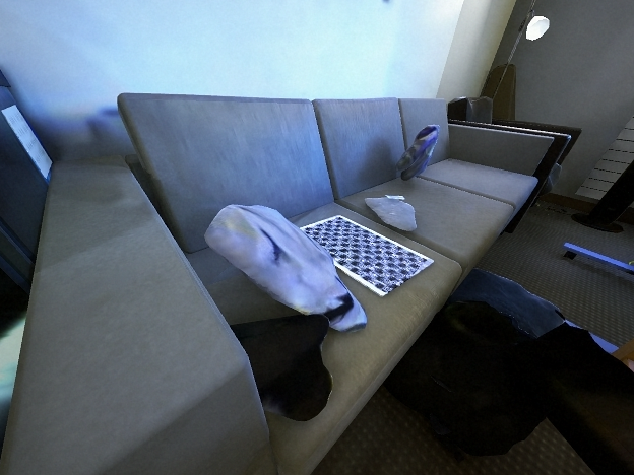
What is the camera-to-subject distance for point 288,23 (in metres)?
0.769

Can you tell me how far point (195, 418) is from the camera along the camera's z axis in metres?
0.166

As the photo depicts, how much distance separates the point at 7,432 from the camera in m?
0.138

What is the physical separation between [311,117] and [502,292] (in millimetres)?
942

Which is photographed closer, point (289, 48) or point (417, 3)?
point (289, 48)

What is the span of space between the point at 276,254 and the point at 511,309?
0.837m

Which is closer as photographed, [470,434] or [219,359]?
[219,359]

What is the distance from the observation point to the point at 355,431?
0.654 meters

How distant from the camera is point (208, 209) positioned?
58.7cm

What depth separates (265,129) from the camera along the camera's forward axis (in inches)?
26.43

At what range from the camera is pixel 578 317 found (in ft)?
3.353

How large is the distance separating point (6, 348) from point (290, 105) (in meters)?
0.785

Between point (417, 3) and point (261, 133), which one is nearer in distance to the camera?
point (261, 133)

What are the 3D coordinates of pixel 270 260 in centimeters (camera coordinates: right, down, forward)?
(-8.1, 4.0, 38.7)

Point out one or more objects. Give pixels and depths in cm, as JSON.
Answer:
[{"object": "chequered board", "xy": [374, 252], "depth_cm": 60.7}]

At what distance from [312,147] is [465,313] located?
26.73 inches

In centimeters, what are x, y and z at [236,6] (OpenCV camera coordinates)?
(-24.4, -70.0, 65.6)

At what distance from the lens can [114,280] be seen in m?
0.239
